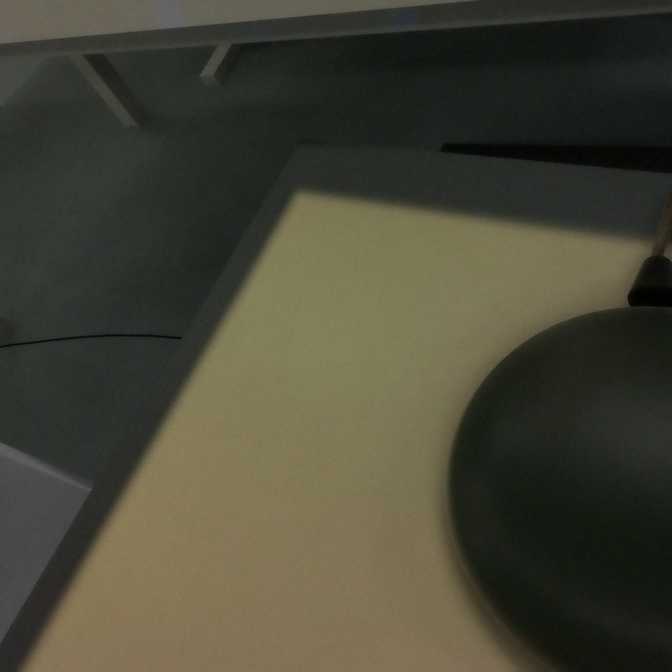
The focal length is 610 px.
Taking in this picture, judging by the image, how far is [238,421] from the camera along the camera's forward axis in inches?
7.37

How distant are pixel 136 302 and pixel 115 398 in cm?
21.7

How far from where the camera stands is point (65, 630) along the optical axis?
0.567 ft

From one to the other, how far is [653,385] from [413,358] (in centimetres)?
6.9

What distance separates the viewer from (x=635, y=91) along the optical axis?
1091mm

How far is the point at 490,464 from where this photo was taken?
0.13 m

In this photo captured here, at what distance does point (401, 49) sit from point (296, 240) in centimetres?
131.8

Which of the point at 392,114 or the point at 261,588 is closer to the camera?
the point at 261,588

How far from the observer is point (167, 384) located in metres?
0.20

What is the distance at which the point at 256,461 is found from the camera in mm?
178

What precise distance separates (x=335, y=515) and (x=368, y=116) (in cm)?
125.2

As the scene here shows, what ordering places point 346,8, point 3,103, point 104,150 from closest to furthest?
point 346,8 → point 104,150 → point 3,103

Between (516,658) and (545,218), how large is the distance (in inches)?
4.75

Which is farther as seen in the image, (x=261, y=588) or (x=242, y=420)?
(x=242, y=420)

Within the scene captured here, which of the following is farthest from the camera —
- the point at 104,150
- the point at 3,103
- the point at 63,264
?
the point at 3,103

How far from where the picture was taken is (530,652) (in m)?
0.12

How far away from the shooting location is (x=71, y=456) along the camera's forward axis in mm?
1122

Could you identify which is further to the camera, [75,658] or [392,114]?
[392,114]

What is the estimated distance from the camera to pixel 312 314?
7.78 inches

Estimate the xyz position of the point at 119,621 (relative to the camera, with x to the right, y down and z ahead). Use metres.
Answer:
(-0.060, 0.079, 0.168)

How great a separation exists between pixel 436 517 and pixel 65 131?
183.4cm

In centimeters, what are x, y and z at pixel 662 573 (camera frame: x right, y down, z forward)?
(5.7, 4.2, 10.7)

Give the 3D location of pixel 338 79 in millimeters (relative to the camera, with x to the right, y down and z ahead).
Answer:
(7, -586, 1397)
